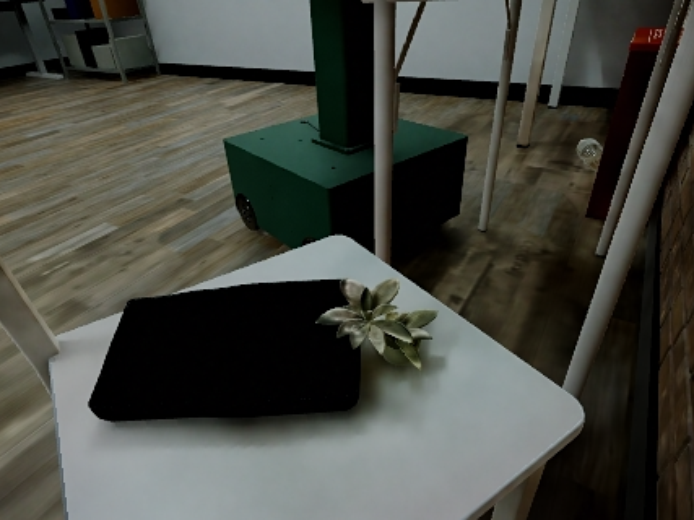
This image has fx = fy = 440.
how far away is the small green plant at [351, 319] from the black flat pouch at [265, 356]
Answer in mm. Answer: 88 mm
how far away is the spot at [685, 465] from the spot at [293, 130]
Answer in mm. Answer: 1284 mm
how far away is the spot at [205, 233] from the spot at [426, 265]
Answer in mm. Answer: 794 mm
